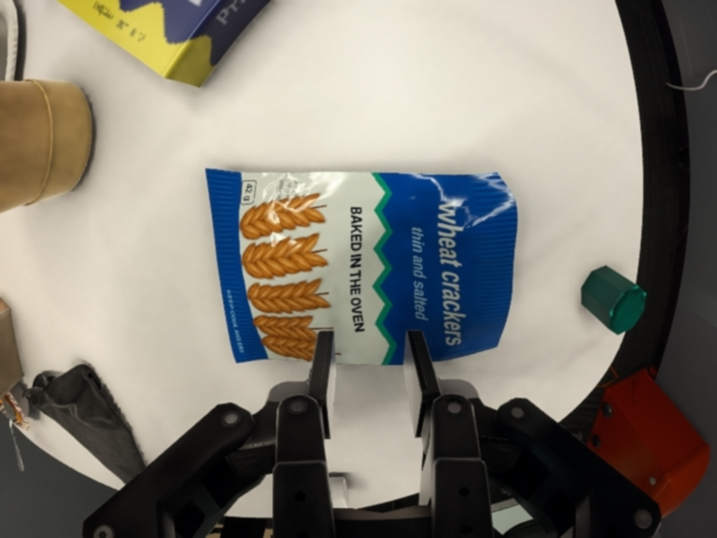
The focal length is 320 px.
Input: Depth-wise, how much farther is the black towel located at column 84, row 399 than the blue snack bag located at column 436, row 240? Measure in meters.
Output: It's 0.087 meters farther away.
Input: What distance is the green block located at column 623, row 302 from the camera at? Measure in meters.
Output: It's roughly 0.168 meters from the lens.
Input: Let me check the distance from the green block located at column 623, row 302 to the black towel located at column 84, row 399. Measure in meters.
Output: The distance is about 0.491 meters.
Input: Find which of the spot at pixel column 222, row 474 and the spot at pixel column 410, row 177 lies farther from the camera.
Output: The spot at pixel column 410, row 177, by depth.
Input: How far is the spot at pixel column 478, row 276 from where the picture was taken? Measure in meters.
Output: About 0.158 meters from the camera.
